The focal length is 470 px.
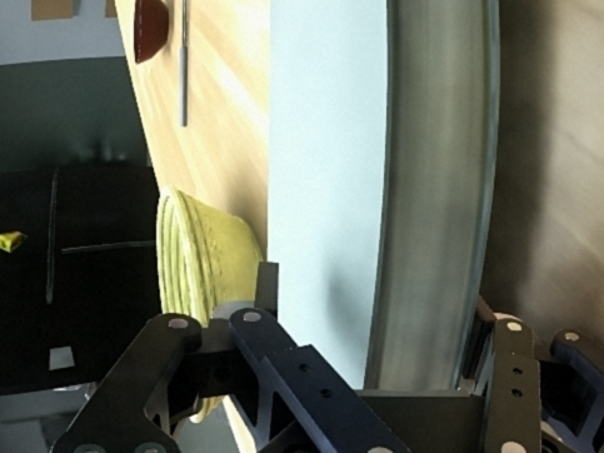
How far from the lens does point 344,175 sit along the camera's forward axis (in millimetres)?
144

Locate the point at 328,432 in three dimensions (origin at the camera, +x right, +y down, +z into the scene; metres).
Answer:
(0.005, 0.035, 0.077)

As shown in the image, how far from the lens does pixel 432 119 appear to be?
11.9cm

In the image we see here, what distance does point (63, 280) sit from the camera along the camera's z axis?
66.53 inches

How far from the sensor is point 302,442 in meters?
0.082

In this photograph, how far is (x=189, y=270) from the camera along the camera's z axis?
32.4 centimetres

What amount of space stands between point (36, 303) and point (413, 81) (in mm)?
1795

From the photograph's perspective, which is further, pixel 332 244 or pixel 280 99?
pixel 280 99

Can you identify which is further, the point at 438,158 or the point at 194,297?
the point at 194,297

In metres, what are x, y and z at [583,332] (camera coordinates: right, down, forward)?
(0.086, 0.031, 0.125)

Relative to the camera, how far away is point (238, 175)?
1.400 ft

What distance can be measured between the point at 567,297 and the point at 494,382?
2.24 inches

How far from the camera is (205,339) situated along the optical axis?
0.384 ft

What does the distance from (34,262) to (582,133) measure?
2035 mm

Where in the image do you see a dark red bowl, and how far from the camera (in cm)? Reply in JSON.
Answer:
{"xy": [153, 15], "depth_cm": 67.6}

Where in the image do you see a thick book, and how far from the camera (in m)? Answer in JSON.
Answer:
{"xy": [363, 38], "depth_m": 0.122}

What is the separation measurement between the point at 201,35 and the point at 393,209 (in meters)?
0.473

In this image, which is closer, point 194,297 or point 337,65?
point 337,65

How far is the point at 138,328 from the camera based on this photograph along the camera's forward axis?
59.77 inches
